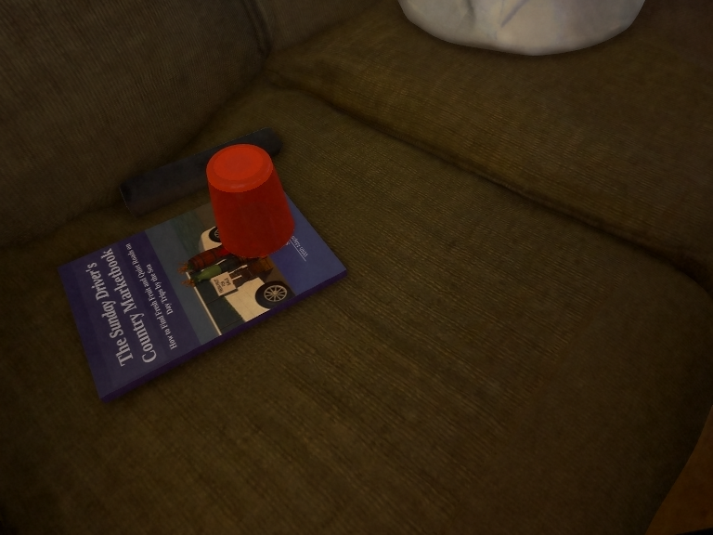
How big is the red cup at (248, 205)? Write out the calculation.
True span: about 10.3 cm
Edges: (229, 146), (265, 255)
Apparent span = sqrt((265 - 229)^2 + (255 - 146)^2) = 115 px
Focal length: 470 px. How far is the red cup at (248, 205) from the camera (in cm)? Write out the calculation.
Depth = focal length * true span / apparent span = 470 * 10.3 / 115 = 42.1 cm
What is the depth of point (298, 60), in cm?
65.9
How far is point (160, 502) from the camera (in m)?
0.338
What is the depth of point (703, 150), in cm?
52.4
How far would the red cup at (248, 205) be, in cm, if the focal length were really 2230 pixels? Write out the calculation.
Depth = focal length * true span / apparent span = 2230 * 10.3 / 115 = 199.7 cm
